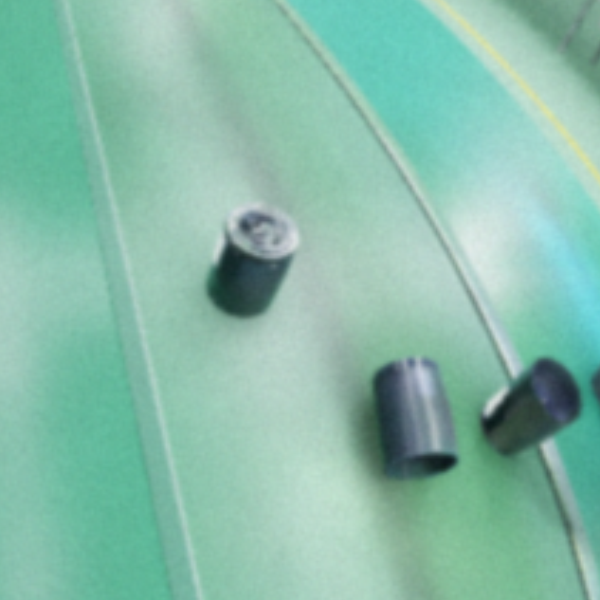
**Distance of the dark grey cylinder located at column 405, row 408 from camera < 98 cm? Write 1 for yes and 0 for no.**
1

**Work out which of pixel column 499, row 226 and pixel column 191, row 564 is closer to the camera. Reply in plain English.**
In the comparison between pixel column 499, row 226 and pixel column 191, row 564, the closer to the camera is pixel column 191, row 564.

**Is pixel column 157, row 137 nearer than 90 cm to the camera or not? Write 1 for yes and 0 for no.**
1

